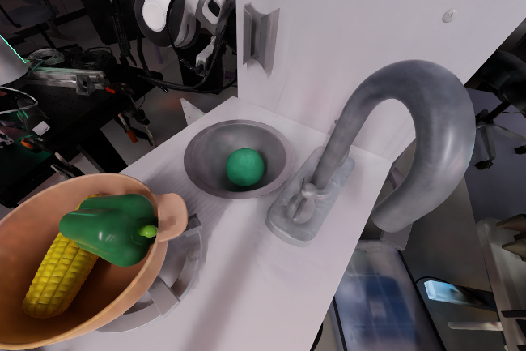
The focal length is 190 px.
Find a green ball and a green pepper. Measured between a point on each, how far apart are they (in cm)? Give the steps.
Green ball: at (248, 161), depth ≈ 28.9 cm
Green pepper: at (123, 215), depth ≈ 12.2 cm
Gap across the image ≈ 10.5 cm
Depth gap = 28.9 − 12.2 = 16.7 cm
Distance = √(gap across the image² + depth gap²) = √(10.5² + 16.7²) = 19.7 cm
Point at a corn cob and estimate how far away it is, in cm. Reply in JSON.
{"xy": [57, 292], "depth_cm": 13.0}
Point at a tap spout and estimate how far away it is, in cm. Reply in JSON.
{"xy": [419, 82], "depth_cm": 9.3}
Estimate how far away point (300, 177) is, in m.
0.247
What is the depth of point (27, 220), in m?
0.152
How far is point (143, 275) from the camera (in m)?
0.120
